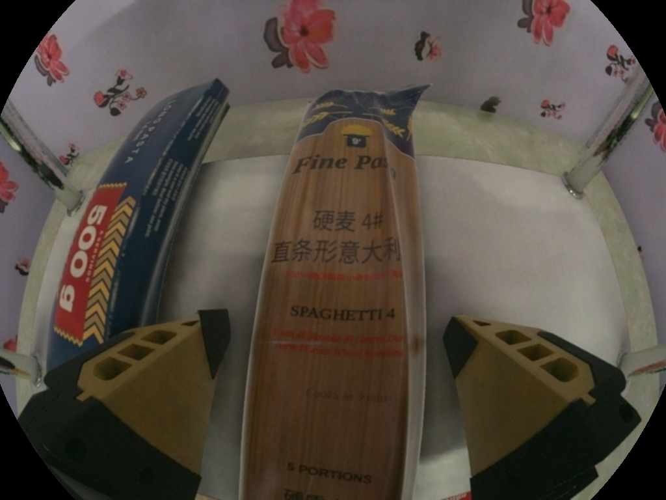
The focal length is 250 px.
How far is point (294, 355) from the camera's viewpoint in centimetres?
7.6

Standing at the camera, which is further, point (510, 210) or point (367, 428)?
point (510, 210)

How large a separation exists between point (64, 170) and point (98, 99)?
0.280 meters

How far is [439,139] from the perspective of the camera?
26.5 centimetres

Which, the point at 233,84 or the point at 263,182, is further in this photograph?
the point at 233,84

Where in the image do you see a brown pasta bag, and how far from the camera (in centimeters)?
[352,438], 6.1 centimeters

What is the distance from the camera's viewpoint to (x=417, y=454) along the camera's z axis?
0.223 ft

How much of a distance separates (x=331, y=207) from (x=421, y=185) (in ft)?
0.214

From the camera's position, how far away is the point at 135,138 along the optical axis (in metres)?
0.112

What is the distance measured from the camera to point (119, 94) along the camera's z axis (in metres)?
0.227

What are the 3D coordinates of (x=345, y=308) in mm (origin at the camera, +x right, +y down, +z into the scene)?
(4, 19, 81)

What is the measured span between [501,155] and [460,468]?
0.335m

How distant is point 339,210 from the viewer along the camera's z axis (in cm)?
10.0

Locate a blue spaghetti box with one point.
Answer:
[106,260]

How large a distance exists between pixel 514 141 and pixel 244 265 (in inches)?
15.25

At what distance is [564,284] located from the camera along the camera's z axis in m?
0.105

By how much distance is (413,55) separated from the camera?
0.236 metres

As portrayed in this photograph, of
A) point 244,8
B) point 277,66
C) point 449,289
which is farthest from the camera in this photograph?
point 277,66

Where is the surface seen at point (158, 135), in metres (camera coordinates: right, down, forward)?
(-0.102, -0.067, 0.109)
